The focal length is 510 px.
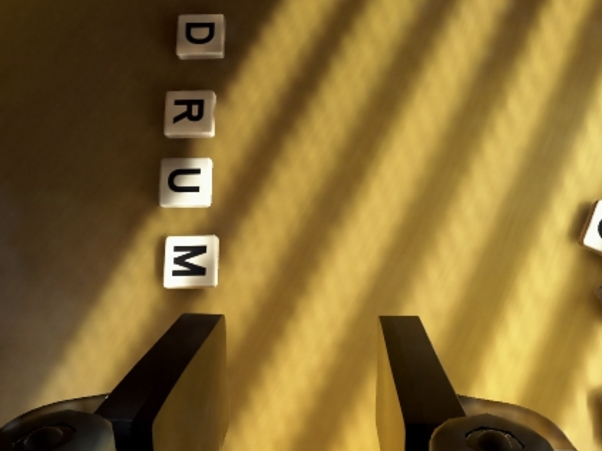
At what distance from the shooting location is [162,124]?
20.5 centimetres

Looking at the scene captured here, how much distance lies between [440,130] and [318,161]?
0.05 meters

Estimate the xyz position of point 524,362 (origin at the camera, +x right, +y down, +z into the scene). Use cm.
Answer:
(7.7, 4.7, 17.1)

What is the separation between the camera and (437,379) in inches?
2.56

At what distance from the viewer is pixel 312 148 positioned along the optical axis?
0.20 meters

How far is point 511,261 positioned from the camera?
0.594 ft

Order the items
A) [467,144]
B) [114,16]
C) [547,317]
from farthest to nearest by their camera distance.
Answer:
[114,16], [467,144], [547,317]

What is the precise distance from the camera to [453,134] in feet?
0.64

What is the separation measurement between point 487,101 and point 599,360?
10.4 centimetres

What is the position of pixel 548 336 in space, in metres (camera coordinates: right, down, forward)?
(0.087, 0.039, 0.173)

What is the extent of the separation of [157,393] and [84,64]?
0.19 metres

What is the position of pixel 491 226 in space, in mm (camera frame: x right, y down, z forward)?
(70, 0, 185)

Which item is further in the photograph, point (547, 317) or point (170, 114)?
point (170, 114)

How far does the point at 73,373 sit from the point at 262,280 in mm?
71

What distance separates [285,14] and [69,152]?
0.10m

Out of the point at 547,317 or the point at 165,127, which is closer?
the point at 547,317

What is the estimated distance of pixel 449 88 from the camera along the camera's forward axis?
0.663ft

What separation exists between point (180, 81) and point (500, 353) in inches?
6.25

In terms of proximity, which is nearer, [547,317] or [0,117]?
[547,317]

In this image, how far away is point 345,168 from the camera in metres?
0.20

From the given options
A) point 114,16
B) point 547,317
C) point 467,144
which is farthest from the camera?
point 114,16

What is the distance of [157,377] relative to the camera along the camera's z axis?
0.07 m

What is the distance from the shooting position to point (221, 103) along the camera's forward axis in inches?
8.11
